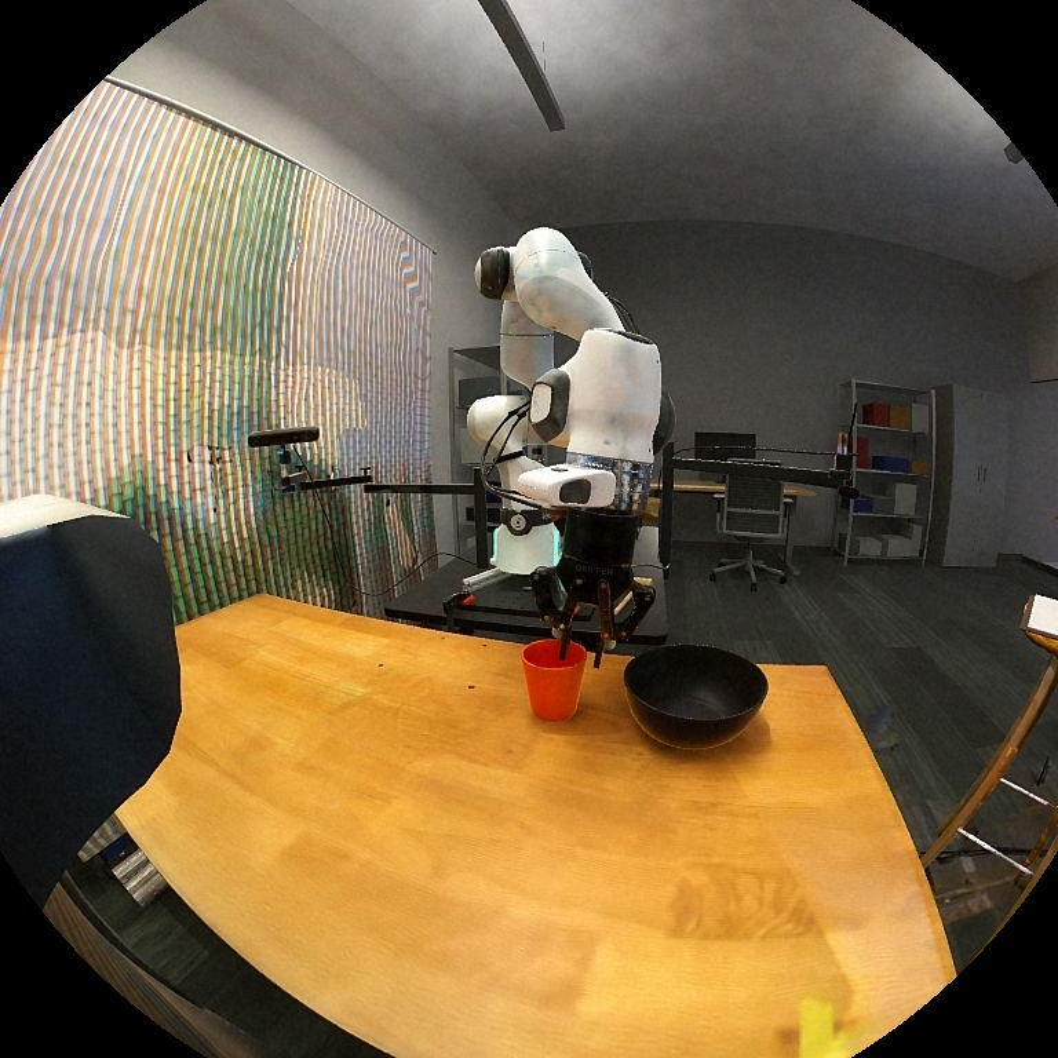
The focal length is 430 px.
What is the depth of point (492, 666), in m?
0.622
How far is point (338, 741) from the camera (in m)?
0.423
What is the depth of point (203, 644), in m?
0.625
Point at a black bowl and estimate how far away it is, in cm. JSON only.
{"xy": [674, 712], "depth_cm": 47.2}
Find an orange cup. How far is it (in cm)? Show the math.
Pixel: (557, 679)
Endpoints: (526, 680), (582, 680)
Size in the image = 582 - 526 = 56 px
Actual size: about 6.5 cm
Distance from the camera = focal length * actual size / size in the image = 430 * 6.5 / 56 = 49.9 cm
